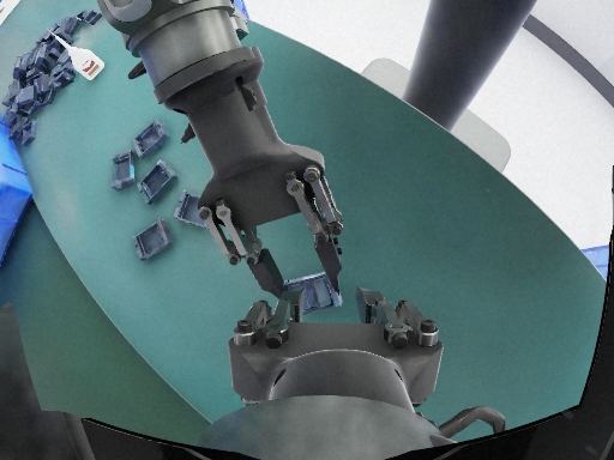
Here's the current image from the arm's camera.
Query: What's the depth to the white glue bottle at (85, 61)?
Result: 34.5 cm
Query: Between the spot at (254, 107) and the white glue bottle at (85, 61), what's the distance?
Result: 41.6 cm
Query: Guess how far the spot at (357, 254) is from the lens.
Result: 29.7 cm
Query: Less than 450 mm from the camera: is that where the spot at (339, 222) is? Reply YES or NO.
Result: YES
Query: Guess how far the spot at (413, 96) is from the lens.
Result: 50.1 cm
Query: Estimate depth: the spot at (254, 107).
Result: 16.7 cm
